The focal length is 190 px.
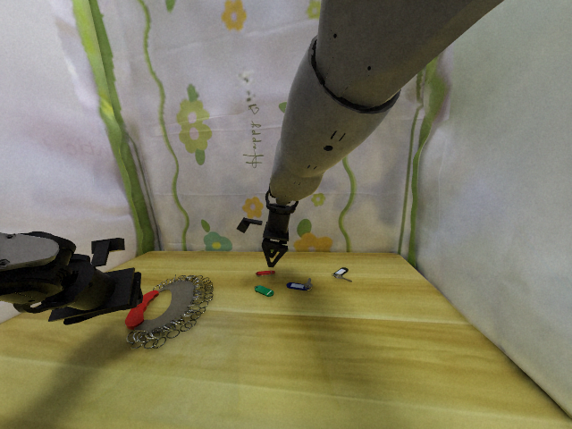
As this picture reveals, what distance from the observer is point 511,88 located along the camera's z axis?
0.287 meters

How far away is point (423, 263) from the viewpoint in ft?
1.765

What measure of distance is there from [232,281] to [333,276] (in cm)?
28.8

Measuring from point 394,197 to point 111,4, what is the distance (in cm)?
108.9

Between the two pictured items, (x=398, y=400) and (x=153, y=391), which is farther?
(x=153, y=391)

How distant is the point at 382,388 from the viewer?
259 mm

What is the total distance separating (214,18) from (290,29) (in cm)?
23.6

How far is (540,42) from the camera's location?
9.89 inches

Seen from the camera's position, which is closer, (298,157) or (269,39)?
(298,157)

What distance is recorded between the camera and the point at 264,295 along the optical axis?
0.461 metres

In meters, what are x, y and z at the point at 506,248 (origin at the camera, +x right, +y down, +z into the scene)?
(0.323, 0.049, 0.274)

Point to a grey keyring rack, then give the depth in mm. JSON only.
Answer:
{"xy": [182, 288], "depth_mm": 504}

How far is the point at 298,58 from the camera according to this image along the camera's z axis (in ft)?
1.798

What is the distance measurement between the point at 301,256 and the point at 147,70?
0.813m

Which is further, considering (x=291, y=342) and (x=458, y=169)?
(x=458, y=169)

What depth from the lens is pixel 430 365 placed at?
0.285 m

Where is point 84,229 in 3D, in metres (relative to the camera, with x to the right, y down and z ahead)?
(-0.592, 0.043, 0.549)

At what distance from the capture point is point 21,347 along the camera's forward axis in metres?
0.355
